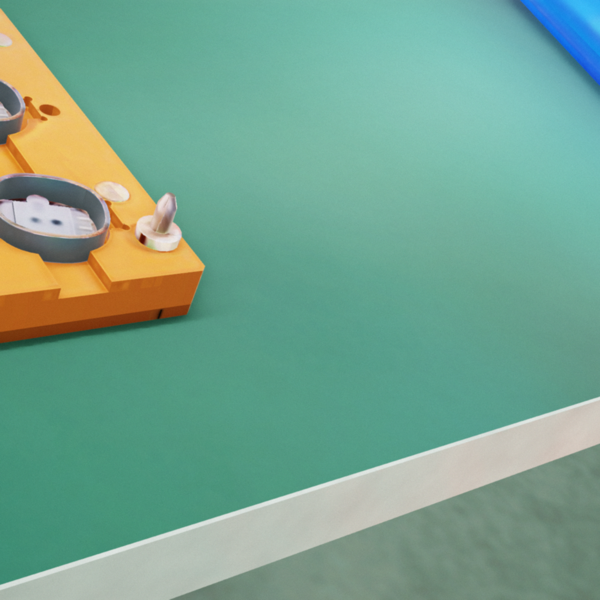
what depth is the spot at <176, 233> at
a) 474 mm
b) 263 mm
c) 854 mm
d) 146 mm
b
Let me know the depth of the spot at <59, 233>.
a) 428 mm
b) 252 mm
b
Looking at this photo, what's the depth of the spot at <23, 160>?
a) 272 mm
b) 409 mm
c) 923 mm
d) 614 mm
a
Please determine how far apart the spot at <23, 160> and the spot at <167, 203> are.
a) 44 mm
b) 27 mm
a
